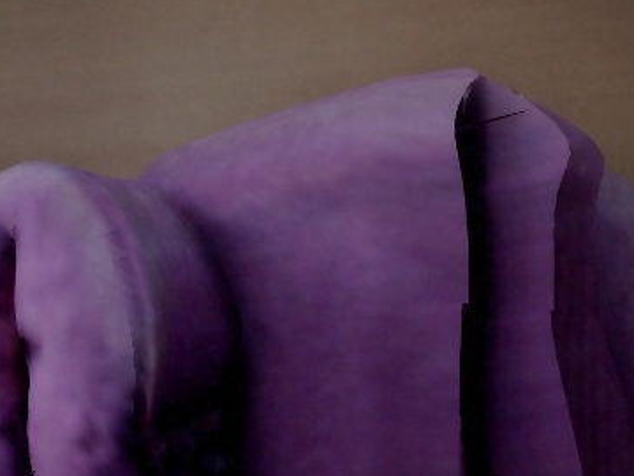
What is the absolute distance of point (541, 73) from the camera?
19.9cm

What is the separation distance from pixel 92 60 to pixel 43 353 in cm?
11.8

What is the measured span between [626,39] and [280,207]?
110mm

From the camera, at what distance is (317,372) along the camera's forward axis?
0.107 m

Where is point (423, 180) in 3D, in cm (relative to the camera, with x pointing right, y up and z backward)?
(0.9, 0.5, -10.8)

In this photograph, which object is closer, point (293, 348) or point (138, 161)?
point (293, 348)

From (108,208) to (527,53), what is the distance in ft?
0.385

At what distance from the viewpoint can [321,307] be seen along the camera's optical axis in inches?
4.25

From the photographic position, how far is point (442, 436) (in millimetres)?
101

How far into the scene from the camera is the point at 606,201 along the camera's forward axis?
15.0 cm

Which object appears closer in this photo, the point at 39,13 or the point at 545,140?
the point at 545,140

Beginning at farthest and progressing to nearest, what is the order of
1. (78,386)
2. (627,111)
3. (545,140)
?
1. (627,111)
2. (545,140)
3. (78,386)

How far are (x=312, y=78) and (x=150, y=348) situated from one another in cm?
11.4

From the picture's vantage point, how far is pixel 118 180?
4.29 inches

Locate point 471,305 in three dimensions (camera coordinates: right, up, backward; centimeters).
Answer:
(1.4, -0.6, -11.5)

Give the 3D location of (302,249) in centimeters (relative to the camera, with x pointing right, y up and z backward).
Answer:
(-0.1, -0.1, -10.9)

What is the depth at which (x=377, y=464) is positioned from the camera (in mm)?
101

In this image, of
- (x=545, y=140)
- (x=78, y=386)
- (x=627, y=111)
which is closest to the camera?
(x=78, y=386)

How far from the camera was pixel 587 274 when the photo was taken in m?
0.116

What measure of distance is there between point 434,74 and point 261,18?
0.307 ft

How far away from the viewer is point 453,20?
20.3 cm

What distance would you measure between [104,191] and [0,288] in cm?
1.3
